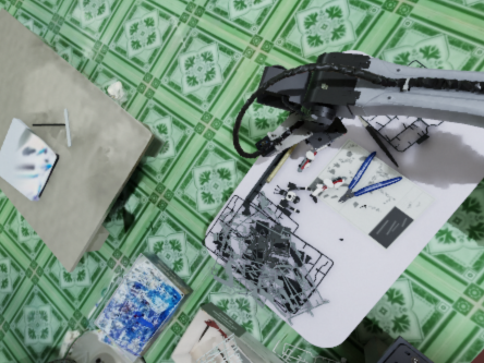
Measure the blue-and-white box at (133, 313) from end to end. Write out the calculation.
Actual size: about 28.1 cm
Opposite edges: (115, 341), (161, 273)
Apparent size = sqrt((161 - 115)^2 + (341 - 273)^2) = 82 px
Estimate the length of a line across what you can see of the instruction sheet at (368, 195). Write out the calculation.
Actual size: about 14.6 cm
Opposite edges: (348, 222), (391, 167)
Apparent size = sqrt((391 - 348)^2 + (222 - 167)^2) = 70 px
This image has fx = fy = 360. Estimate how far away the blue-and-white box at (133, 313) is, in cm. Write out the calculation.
Depth = focal length * actual size / apparent size = 360 * 28.1 / 82 = 123.4 cm
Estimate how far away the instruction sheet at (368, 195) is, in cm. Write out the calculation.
Depth = focal length * actual size / apparent size = 360 * 14.6 / 70 = 75.1 cm
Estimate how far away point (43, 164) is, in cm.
120.5
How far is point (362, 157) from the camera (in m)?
0.786
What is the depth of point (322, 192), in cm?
81.3
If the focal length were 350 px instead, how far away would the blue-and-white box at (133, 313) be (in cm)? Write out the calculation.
Depth = focal length * actual size / apparent size = 350 * 28.1 / 82 = 119.9 cm
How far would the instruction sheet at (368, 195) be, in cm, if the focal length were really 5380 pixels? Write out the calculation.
Depth = focal length * actual size / apparent size = 5380 * 14.6 / 70 = 1122.1 cm
